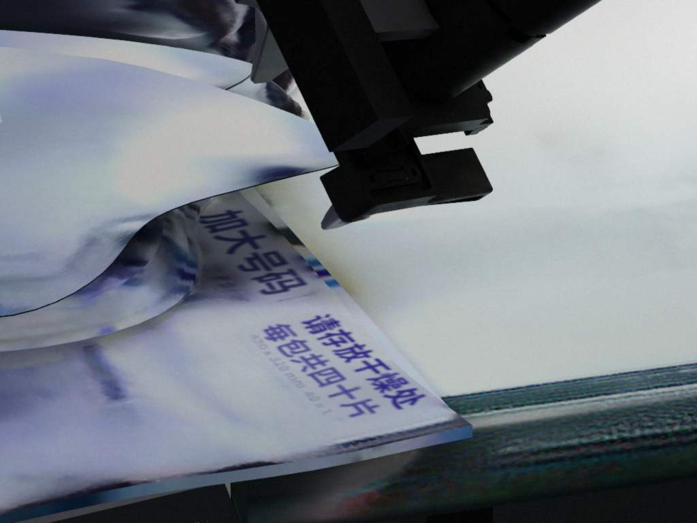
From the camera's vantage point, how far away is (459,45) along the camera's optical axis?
1045mm

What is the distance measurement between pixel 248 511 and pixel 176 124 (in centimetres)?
23.3

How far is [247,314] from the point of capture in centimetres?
127.0

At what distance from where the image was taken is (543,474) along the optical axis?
3.994ft

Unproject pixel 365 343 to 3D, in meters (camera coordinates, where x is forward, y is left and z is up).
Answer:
(1.245, -0.008, -0.038)

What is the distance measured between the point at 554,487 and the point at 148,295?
0.207 meters

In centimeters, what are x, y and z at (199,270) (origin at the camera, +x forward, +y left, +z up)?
(130.1, 7.1, -0.4)

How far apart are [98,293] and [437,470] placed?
174 millimetres

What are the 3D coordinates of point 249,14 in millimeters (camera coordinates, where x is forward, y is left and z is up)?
(1472, 54, 133)

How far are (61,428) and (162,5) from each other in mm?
361

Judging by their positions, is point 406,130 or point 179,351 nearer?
point 406,130

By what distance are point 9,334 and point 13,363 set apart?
0.045ft

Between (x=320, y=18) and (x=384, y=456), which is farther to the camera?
(x=384, y=456)

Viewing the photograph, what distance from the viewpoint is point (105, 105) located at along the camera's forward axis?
4.437 feet

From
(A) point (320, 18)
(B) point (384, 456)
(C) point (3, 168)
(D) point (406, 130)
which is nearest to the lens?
(A) point (320, 18)

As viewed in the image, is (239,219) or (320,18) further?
(239,219)

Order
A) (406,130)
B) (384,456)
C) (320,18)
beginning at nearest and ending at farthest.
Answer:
(320,18) → (406,130) → (384,456)

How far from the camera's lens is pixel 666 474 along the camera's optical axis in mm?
1234

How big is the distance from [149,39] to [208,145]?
5.34 inches

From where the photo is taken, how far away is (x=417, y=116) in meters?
1.062

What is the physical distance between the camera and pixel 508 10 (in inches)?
40.58

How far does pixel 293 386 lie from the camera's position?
121.2cm

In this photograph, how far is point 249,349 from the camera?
1242 millimetres
